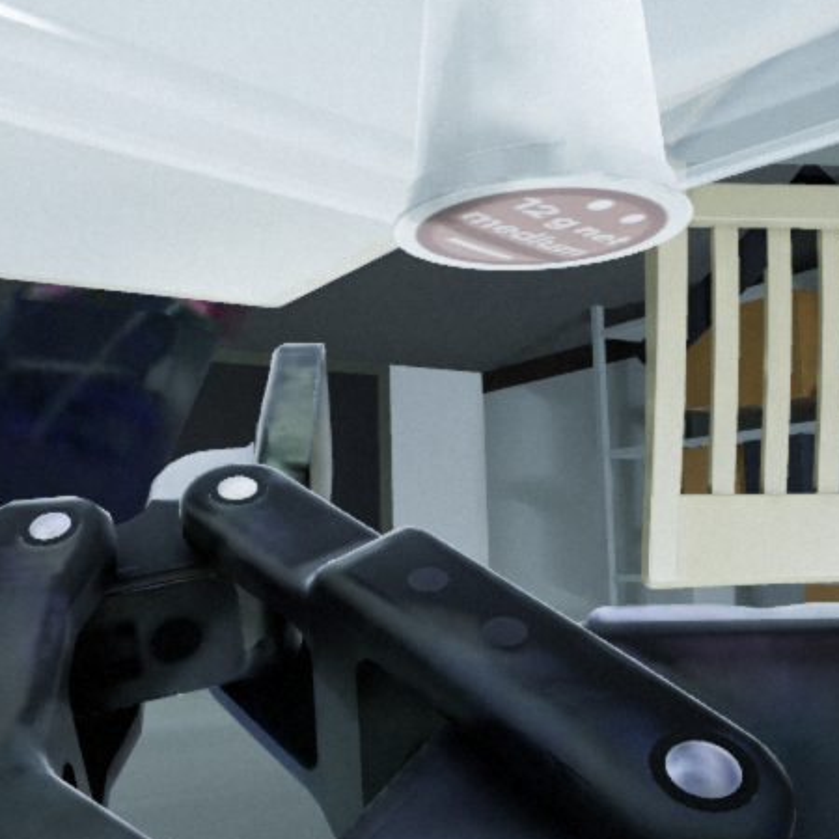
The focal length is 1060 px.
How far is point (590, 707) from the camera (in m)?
0.07
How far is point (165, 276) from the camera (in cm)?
38.4
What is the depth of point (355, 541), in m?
0.10
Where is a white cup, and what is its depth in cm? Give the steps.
Location: (537, 150)
Edge pixels: (416, 128), (652, 72)
Span in pixels = sqrt((652 - 416)^2 + (128 - 72)^2) = 243 px
True span: about 3.9 cm
Depth = focal length * true span / span in pixels = 1060 * 3.9 / 243 = 17.0 cm
